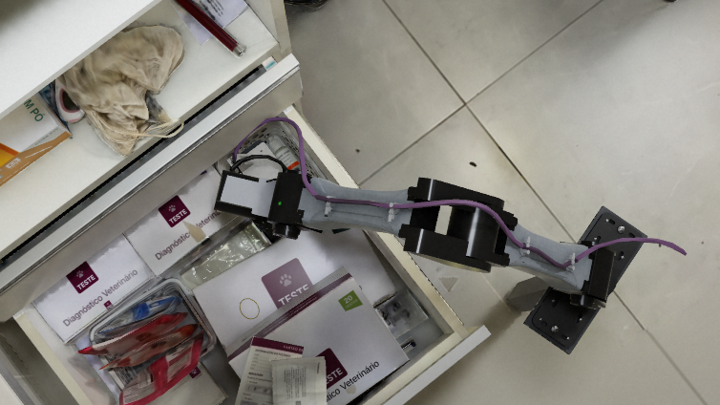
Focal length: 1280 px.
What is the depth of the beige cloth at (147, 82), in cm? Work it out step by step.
Actual size ≈ 13.9 cm
Opposite edges: (92, 123), (184, 56)
Size in the image = √((184 − 92)² + (123 − 56)²) = 114 px
Depth = focal length × actual size ÷ size in the image = 1280 × 13.9 ÷ 114 = 156.1 cm
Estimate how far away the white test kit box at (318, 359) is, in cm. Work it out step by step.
Actual size ≈ 17.1 cm
Opposite edges: (281, 306), (349, 403)
Size in the image = √((349 − 281)² + (403 − 306)²) = 118 px
Depth = focal length × actual size ÷ size in the image = 1280 × 17.1 ÷ 118 = 185.5 cm
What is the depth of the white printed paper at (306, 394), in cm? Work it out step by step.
Actual size ≈ 7.6 cm
Opposite edges: (273, 396), (326, 393)
Size in the image = √((326 − 273)² + (396 − 393)²) = 53 px
Depth = focal length × actual size ÷ size in the image = 1280 × 7.6 ÷ 53 = 183.5 cm
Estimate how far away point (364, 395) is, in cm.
197.6
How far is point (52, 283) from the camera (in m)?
1.752
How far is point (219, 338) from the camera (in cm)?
190.3
